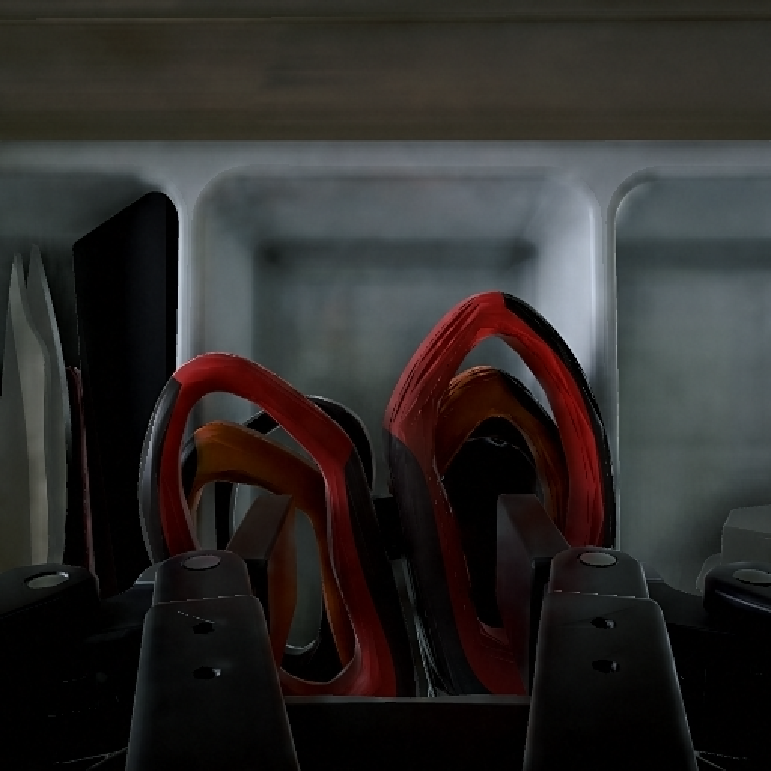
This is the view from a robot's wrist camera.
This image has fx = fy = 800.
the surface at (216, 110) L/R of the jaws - Left
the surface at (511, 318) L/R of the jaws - Right
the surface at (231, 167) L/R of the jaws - Left
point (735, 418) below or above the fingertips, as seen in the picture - Above
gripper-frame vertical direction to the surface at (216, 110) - Up
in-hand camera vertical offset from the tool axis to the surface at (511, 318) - Up: 0.043 m
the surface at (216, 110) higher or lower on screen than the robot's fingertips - Higher
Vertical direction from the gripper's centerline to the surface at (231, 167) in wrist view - Up
